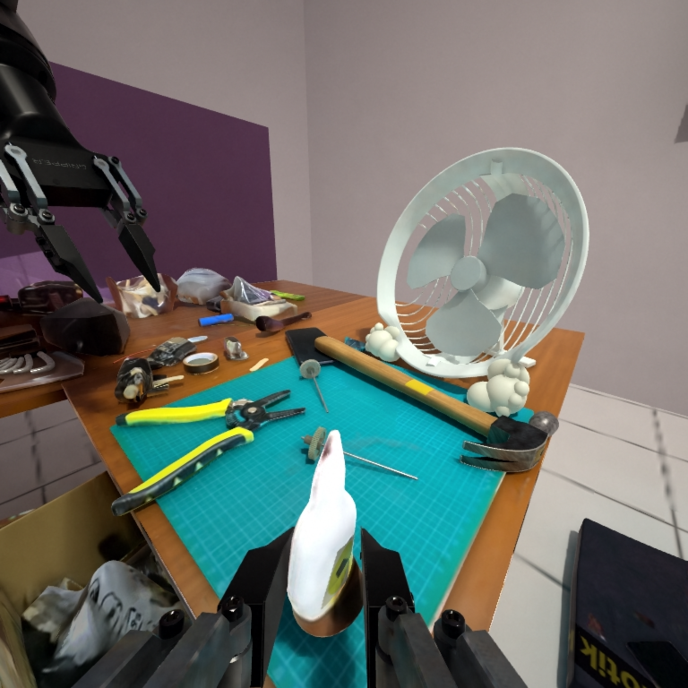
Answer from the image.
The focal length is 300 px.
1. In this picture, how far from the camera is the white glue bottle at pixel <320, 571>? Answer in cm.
11.1
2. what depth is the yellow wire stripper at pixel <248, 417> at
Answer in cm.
29.1
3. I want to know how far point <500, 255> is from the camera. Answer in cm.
34.8
